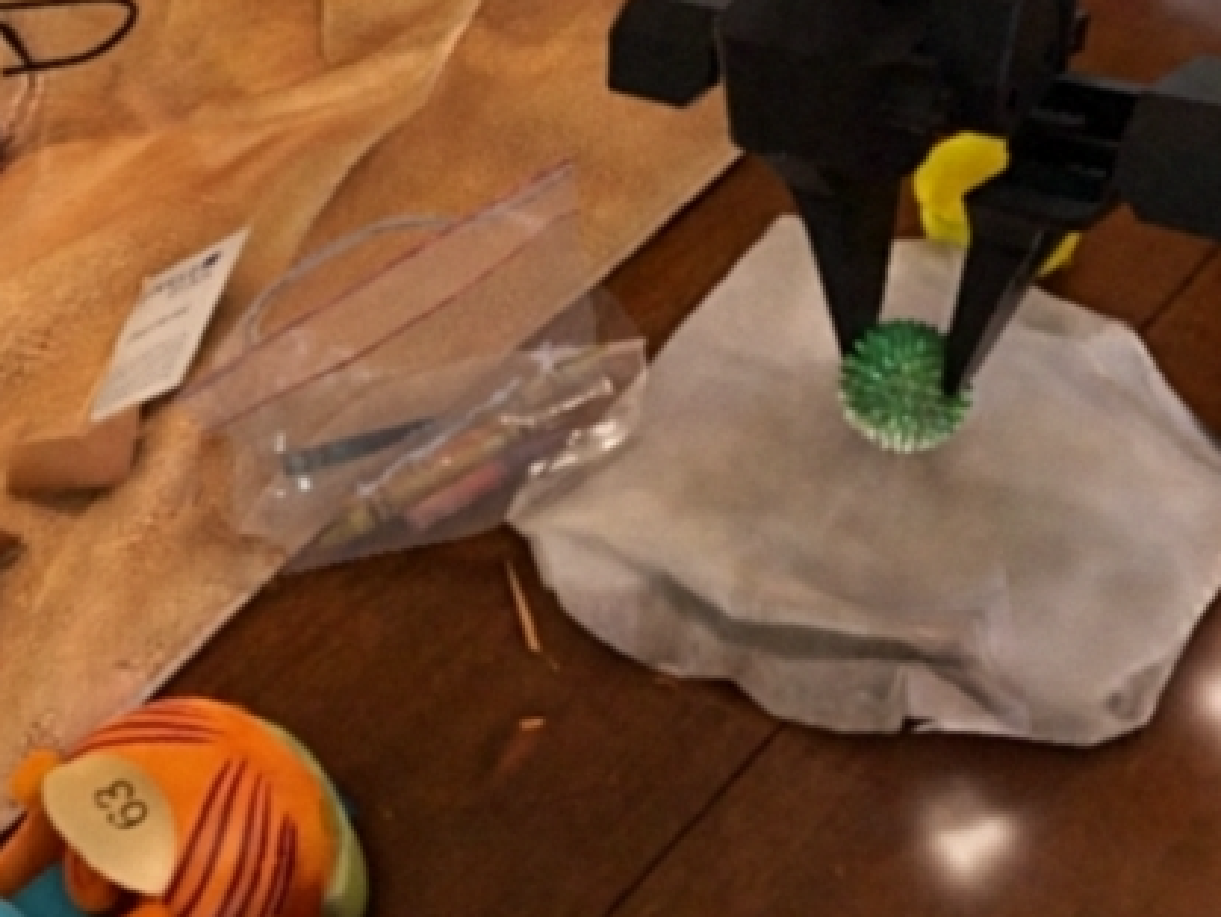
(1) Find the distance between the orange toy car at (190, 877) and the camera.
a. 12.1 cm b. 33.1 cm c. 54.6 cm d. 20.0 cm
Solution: b
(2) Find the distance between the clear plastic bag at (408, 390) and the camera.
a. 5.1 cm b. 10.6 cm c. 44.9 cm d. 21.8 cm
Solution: c
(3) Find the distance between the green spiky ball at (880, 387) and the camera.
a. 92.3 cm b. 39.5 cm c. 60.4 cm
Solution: b
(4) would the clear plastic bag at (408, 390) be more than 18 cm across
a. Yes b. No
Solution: b
